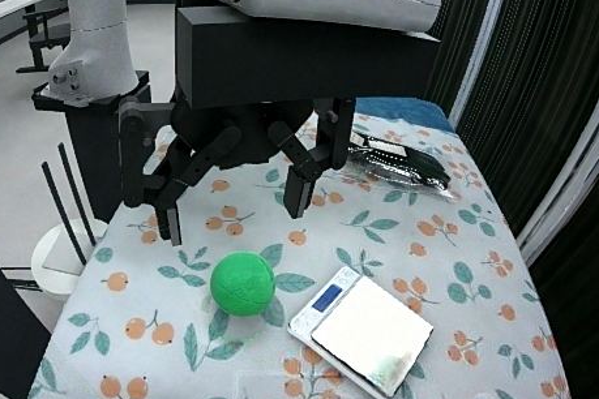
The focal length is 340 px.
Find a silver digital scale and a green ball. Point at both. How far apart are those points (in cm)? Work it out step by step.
Silver digital scale: pixel (356, 329), depth ~ 31.7 cm
Green ball: pixel (231, 283), depth ~ 29.2 cm
Gap in the image plane ~ 12.7 cm
Depth gap = 31.7 - 29.2 = 2.5 cm
Distance = sqrt(gap in the image plane**2 + depth gap**2) = sqrt(12.7**2 + 2.5**2) = 12.9 cm
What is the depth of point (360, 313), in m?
0.330
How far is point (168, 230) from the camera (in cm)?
21.9
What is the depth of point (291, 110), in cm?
18.6
